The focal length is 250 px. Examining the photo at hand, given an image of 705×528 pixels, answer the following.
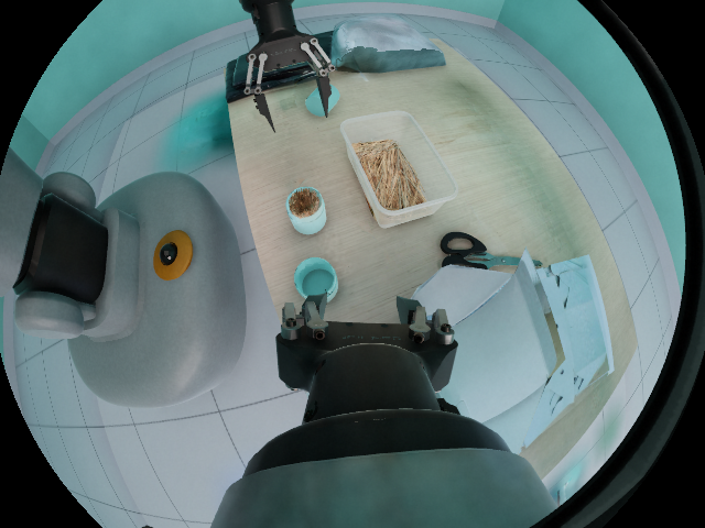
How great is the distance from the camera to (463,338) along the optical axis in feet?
0.78

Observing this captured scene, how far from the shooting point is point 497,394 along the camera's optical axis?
21.5 centimetres

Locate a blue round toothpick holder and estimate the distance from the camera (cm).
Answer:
(300, 224), 32.7 cm

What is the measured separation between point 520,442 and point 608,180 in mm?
1556

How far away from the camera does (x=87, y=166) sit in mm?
799

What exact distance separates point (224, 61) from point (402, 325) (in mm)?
1696

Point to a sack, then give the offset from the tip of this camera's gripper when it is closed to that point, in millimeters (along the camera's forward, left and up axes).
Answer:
[408, 50], offset (177, -118, 516)

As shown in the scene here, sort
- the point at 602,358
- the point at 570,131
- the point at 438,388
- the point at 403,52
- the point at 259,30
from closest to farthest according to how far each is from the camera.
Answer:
the point at 438,388
the point at 259,30
the point at 602,358
the point at 403,52
the point at 570,131

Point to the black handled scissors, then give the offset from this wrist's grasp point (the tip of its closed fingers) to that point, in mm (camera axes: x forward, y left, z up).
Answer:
(485,264), offset (110, -194, 31)

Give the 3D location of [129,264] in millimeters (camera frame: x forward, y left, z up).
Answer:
(325, 402, -1)

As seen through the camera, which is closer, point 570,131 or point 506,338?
point 506,338

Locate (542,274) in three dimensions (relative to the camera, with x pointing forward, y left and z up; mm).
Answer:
(348, -330, -18)

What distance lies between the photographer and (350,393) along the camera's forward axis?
62 millimetres

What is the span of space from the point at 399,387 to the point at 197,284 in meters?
0.42

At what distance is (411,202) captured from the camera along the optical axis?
367 millimetres

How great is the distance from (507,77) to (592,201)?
0.89 meters

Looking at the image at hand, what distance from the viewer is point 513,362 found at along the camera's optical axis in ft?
0.72

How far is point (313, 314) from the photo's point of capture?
0.441 ft

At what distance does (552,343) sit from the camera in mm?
219

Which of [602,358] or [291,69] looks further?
[291,69]

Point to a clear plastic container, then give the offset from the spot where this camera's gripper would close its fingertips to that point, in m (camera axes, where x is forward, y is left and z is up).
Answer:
[418,149], offset (0.124, -0.095, 0.213)
